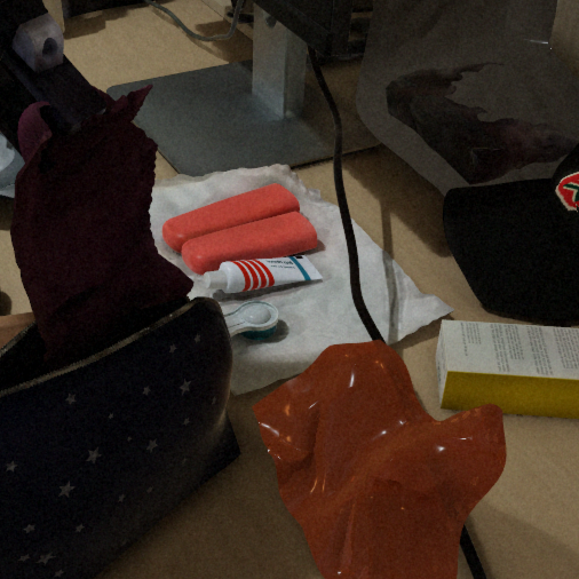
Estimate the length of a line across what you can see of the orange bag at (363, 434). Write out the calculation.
True size ≈ 12.7 cm
Opposite edges: (308, 367), (458, 549)
Size in the image = √((458 − 308)² + (549 − 367)²) = 236 px
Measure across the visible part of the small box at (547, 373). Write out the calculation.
True size ≈ 6.0 cm
Opposite edges: (544, 416), (551, 326)
Size in the image = √((551 − 544)² + (416 − 326)²) = 90 px
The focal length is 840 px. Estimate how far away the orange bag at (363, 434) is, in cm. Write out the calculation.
Distance = focal length × true size / size in the image = 840 × 12.7 / 236 = 45.2 cm
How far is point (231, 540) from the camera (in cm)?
45.3
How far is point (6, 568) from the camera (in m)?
0.39
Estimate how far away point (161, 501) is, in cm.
45.3
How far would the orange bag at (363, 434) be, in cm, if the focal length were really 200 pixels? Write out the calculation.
Distance = focal length × true size / size in the image = 200 × 12.7 / 236 = 10.8 cm
